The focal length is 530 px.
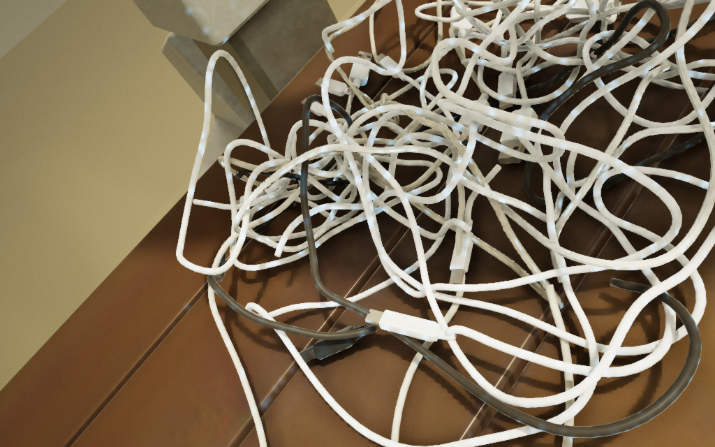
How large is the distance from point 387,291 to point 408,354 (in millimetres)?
33

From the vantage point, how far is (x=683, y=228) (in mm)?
207

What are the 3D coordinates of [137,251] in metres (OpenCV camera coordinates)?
(-0.143, 0.018, 0.345)

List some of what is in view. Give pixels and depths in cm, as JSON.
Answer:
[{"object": "black cable", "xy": [664, 21], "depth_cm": 18.9}, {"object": "white cable", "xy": [530, 208], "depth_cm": 20.7}, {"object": "charging cable", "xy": [534, 266], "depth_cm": 20.2}]

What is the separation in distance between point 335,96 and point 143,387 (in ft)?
0.687

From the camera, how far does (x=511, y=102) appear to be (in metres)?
0.269

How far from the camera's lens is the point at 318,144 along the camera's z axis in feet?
1.089

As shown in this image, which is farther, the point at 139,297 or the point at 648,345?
the point at 139,297

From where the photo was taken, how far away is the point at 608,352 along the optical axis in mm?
156

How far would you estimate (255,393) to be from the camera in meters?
0.245

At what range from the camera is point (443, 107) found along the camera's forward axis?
0.209m

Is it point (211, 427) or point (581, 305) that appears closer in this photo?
point (581, 305)

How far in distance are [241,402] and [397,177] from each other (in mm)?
138

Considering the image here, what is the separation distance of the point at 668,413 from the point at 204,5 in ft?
1.526

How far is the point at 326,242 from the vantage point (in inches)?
11.05

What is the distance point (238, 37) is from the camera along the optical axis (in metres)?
0.531

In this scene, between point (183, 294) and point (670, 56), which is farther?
point (183, 294)

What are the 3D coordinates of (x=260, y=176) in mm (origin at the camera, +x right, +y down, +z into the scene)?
(-61, -30, 337)
